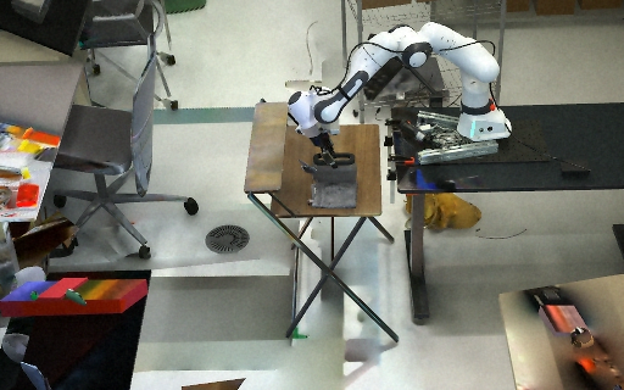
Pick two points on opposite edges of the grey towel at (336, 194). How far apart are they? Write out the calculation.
Physical span ≈ 18.8 cm
Endpoints: (312, 194), (357, 194)
Apparent span = 357 − 312 = 45 px
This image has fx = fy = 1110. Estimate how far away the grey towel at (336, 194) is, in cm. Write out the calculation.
Distance from the camera = focal length × physical span ÷ apparent span = 1110 × 18.8 ÷ 45 = 463.7 cm
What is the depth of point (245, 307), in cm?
505.4
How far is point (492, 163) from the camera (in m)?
4.59
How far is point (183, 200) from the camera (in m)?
5.54
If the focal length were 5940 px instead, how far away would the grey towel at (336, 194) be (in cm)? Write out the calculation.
Distance from the camera = focal length × physical span ÷ apparent span = 5940 × 18.8 ÷ 45 = 2481.6 cm
